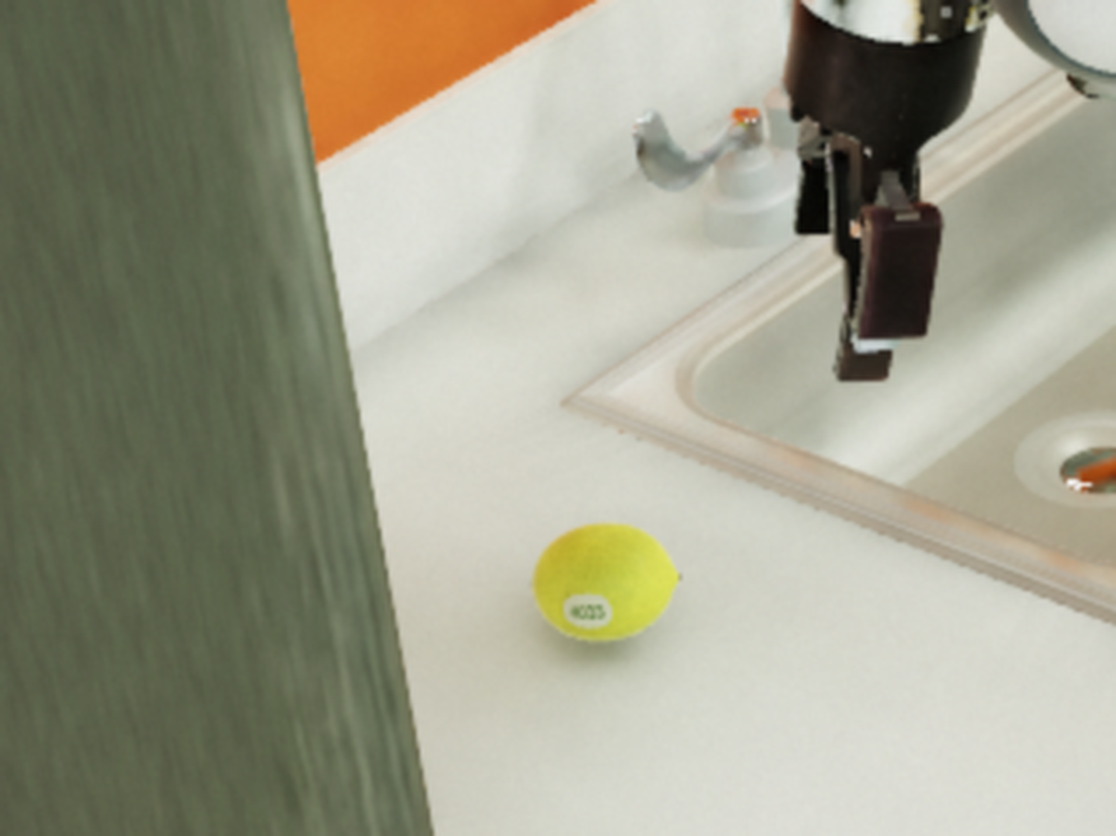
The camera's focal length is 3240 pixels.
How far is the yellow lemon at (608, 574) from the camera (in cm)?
142.1
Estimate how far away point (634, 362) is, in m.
1.617
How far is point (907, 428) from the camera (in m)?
1.720
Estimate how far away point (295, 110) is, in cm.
70.9
